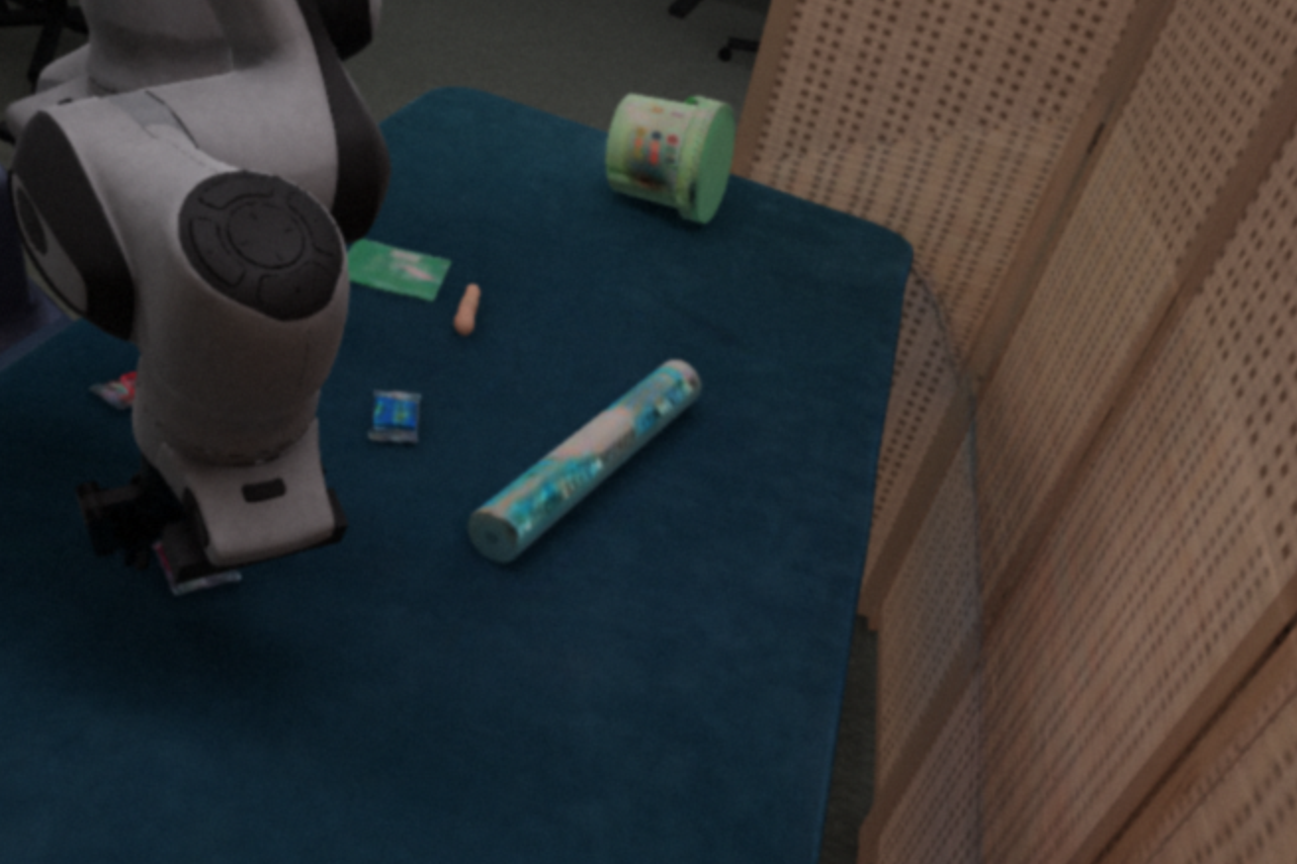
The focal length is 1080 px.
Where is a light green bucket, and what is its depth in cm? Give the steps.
Pixel: (631, 159)
Edge pixels: (647, 199), (667, 100)
Size in pixels = √((667 − 647)² + (199 − 100)²) = 101 px
Real size ≈ 12.0 cm
Distance = focal length × real size ÷ size in pixels = 1080 × 12.0 ÷ 101 = 128.3 cm
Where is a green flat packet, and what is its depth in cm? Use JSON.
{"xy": [394, 265], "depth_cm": 109.9}
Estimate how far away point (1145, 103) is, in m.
1.30
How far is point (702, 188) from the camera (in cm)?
132.4
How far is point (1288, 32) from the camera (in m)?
0.97
